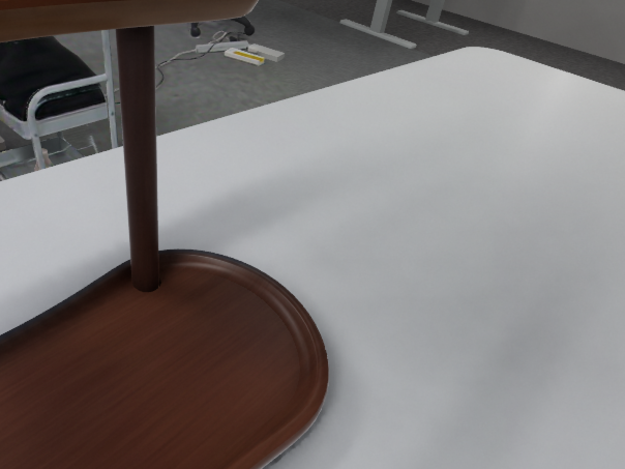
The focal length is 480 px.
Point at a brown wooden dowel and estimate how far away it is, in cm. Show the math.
Position in the image: (145, 184)
Opposite edges: (124, 159), (157, 158)
Span in the image = sqrt((157 - 124)^2 + (159 - 158)^2) = 33 px
Real span ≈ 1.5 cm
Distance from the camera = focal length * real span / span in the image = 480 * 1.5 / 33 = 21.8 cm
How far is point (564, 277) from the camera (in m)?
0.33
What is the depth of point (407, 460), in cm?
21.8
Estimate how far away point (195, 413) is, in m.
0.21
